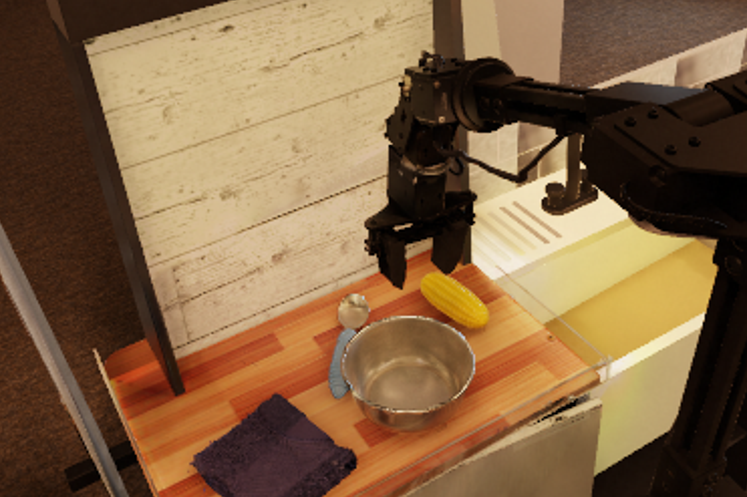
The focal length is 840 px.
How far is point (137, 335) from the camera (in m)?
1.62
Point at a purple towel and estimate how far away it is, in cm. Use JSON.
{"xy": [270, 441], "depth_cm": 71.9}
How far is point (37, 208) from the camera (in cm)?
201.3
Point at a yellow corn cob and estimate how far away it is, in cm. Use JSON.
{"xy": [456, 306], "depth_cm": 81.6}
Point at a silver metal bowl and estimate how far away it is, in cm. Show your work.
Pixel: (387, 363)
Endpoints: (364, 327), (452, 415)
Span in pixels = √((452 - 364)² + (415 - 327)²) = 124 px
Real span ≈ 11.5 cm
Depth = focal length × real span / span in pixels = 840 × 11.5 / 124 = 77.9 cm
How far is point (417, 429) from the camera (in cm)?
71.1
